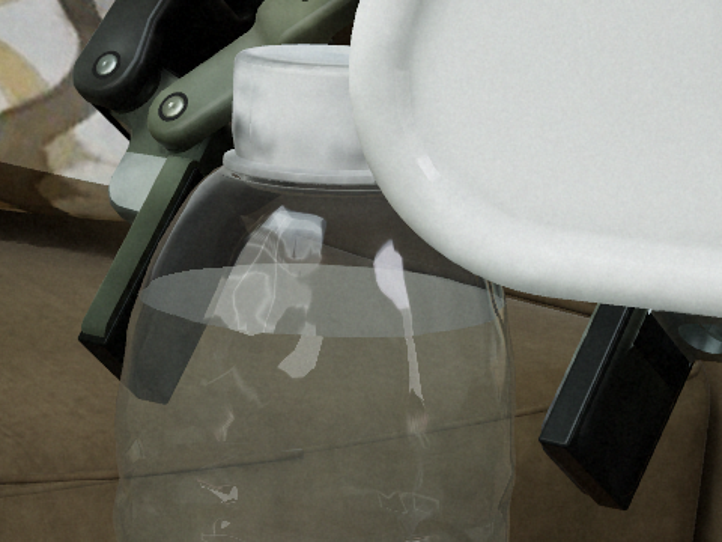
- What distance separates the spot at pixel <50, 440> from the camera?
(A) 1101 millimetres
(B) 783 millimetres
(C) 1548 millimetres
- (A) 1101 millimetres
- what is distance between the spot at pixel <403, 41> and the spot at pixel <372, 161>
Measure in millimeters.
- 12 millimetres
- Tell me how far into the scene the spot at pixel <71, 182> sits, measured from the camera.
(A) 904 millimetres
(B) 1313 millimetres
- (B) 1313 millimetres
